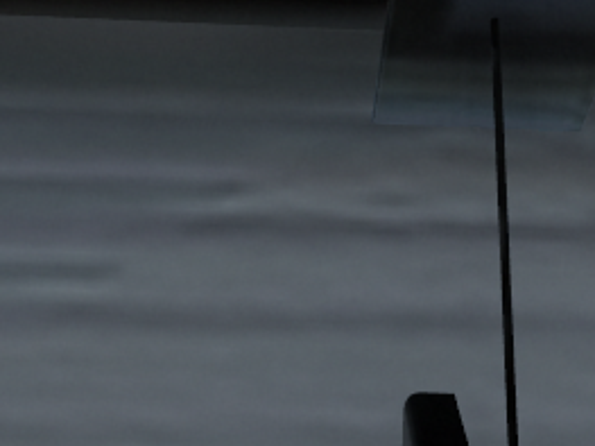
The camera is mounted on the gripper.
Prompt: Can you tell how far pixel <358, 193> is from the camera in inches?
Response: 9.1

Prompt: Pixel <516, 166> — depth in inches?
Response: 9.2

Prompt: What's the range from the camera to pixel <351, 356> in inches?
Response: 8.4

